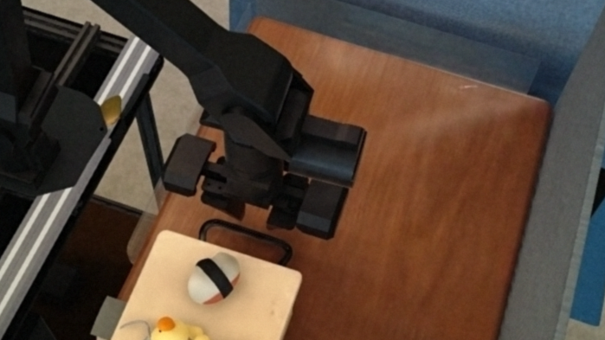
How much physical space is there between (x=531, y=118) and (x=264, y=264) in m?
0.420

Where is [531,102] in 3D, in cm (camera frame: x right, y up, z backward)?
(28.8, 8.5, -110.3)

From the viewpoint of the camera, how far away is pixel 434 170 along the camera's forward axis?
104.9cm

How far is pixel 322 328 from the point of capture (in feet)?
3.110

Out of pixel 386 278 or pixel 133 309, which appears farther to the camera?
pixel 386 278

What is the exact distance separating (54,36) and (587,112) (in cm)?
68.3

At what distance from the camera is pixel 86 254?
1521mm

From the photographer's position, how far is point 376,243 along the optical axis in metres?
1.000

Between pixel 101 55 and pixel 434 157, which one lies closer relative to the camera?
pixel 434 157

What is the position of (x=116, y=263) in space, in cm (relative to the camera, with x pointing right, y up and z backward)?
(-31.9, -16.0, -151.5)

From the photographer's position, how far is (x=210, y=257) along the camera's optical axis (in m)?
0.875

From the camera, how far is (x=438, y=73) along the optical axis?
112.1cm

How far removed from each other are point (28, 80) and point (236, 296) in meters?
0.292

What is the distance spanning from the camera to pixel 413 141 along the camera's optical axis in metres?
1.069

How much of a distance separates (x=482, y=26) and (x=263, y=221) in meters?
0.391

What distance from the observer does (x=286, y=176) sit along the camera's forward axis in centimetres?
90.9
